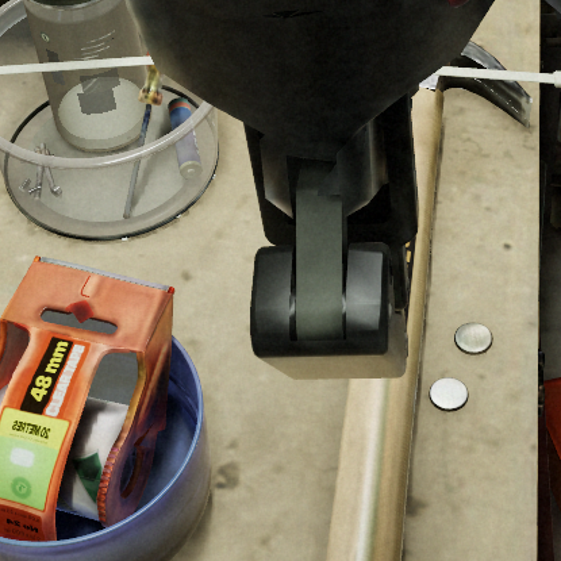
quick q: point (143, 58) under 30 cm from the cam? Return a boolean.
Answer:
False
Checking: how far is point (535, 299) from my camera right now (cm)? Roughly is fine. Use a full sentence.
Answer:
The picture puts point (535, 299) at a depth of 63 cm.
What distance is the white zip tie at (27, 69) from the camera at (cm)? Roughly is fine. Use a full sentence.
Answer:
From where the picture was taken, the white zip tie at (27, 69) is about 64 cm away.
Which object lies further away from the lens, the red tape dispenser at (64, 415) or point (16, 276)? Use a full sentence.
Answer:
When the red tape dispenser at (64, 415) and point (16, 276) are compared by camera distance, the farther is point (16, 276).
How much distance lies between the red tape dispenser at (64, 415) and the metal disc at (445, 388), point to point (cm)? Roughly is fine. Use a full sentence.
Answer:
Measured in 3D, the distance from the red tape dispenser at (64, 415) to the metal disc at (445, 388) is 16 cm.
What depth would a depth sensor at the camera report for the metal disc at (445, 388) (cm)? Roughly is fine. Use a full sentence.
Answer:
The metal disc at (445, 388) lies at roughly 60 cm from the camera.
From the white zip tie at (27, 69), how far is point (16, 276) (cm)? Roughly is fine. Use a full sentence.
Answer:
The real-world distance between the white zip tie at (27, 69) and point (16, 276) is approximately 9 cm.
